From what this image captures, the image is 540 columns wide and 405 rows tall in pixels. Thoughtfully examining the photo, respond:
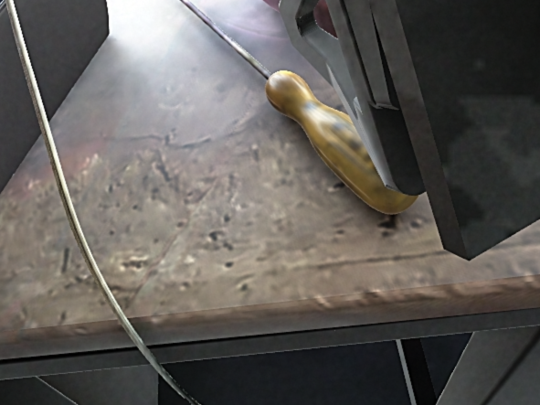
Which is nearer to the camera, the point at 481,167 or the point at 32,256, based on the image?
the point at 481,167

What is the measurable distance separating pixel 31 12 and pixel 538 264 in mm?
273

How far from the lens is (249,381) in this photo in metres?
0.948

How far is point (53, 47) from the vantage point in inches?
11.77

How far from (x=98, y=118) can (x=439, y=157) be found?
0.256 m

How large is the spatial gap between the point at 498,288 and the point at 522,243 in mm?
22

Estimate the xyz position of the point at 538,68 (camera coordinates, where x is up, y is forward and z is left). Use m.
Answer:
(0.019, 0.083, -0.038)

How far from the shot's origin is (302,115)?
0.262m

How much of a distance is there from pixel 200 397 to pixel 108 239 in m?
0.768

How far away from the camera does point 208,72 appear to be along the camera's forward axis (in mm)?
311

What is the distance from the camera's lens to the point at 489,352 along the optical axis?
0.394 meters

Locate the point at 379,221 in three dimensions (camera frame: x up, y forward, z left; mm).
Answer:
(-9, 239, -47)

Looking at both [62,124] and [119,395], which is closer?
[62,124]

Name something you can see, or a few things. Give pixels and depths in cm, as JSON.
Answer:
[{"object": "grey power cord", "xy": [31, 83], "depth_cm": 20.6}, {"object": "yellow handled screwdriver", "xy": [343, 156], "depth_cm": 23.8}]

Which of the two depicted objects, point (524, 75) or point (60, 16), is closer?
point (524, 75)

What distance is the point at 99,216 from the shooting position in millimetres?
258

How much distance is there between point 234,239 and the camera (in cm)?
24.2

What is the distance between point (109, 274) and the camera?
238 mm
